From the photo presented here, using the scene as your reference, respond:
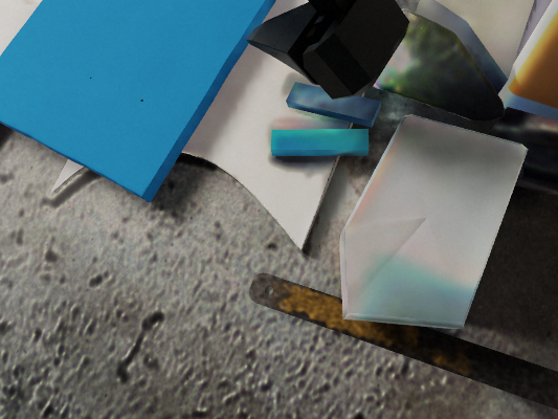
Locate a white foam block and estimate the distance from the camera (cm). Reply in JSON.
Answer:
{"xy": [438, 191], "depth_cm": 27.0}

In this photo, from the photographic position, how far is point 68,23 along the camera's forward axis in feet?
1.244

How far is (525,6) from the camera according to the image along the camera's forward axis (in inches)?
12.86

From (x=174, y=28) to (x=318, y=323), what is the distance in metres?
0.268

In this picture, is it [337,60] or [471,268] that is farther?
[471,268]

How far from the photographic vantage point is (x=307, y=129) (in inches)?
13.18

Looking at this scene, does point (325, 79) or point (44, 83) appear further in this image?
point (44, 83)

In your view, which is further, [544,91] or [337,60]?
[544,91]

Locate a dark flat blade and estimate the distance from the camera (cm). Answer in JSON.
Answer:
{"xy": [519, 379], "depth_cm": 28.5}

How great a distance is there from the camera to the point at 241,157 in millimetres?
350

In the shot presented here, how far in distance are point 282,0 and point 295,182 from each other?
0.571 ft

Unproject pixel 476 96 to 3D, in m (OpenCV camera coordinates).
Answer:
(0.141, -0.080, 0.310)

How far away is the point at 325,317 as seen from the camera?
0.310m

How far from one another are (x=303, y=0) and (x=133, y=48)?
0.501 feet

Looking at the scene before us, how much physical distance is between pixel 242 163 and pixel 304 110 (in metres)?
0.066

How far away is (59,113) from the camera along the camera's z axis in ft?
1.172

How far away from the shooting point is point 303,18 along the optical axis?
0.832 ft

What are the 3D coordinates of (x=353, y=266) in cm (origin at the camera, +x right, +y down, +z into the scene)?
(4.6, 3.6, 27.1)

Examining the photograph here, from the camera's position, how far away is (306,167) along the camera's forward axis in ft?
1.107
